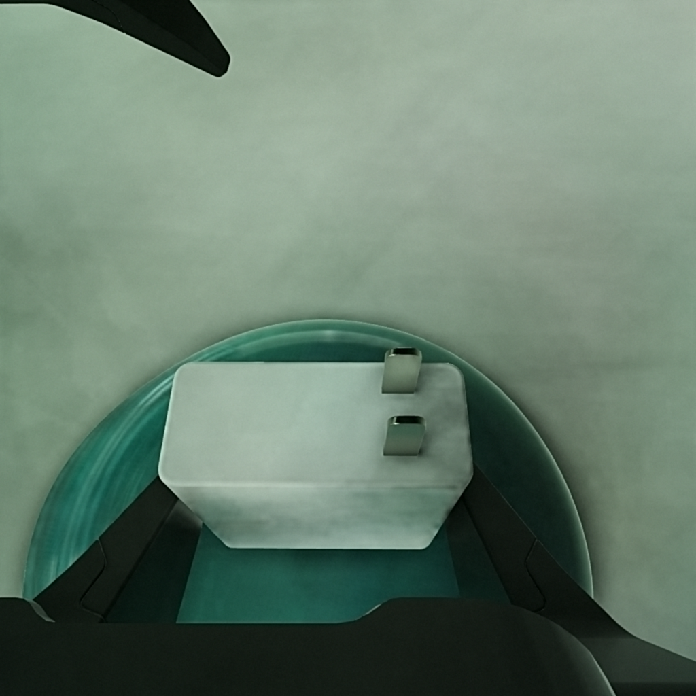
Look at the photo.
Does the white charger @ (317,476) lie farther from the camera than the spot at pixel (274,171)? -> nope
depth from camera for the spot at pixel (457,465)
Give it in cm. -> The camera is 10.5 centimeters from the spot at pixel (457,465).
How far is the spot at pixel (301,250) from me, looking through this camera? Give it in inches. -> Depth: 10.0 inches.
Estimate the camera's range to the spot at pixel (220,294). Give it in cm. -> Looks like 24.3 centimeters.
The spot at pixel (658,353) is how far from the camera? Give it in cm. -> Somewhere near 23.2 centimeters.
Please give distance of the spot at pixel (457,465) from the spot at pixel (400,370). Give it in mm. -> Roughly 21 millimeters.
